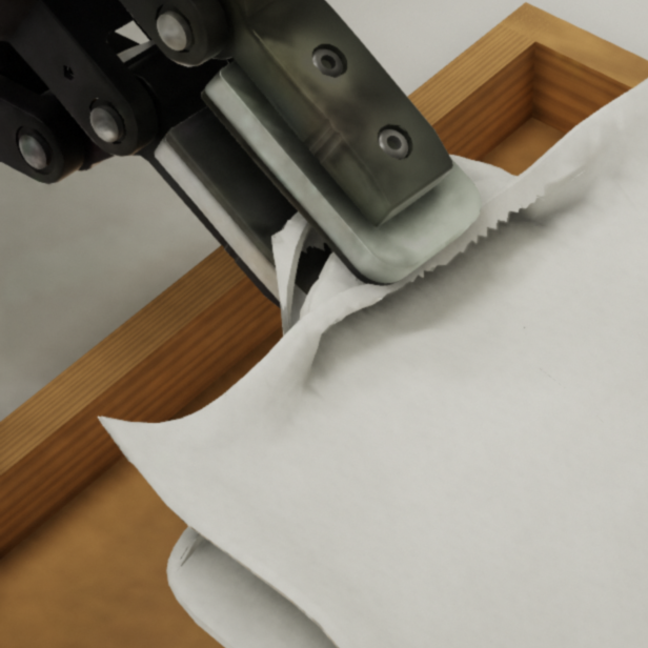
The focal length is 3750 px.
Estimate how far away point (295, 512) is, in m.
0.49
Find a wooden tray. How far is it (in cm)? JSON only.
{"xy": [586, 61], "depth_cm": 65.0}
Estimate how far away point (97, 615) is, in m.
0.57
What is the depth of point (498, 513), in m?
0.51
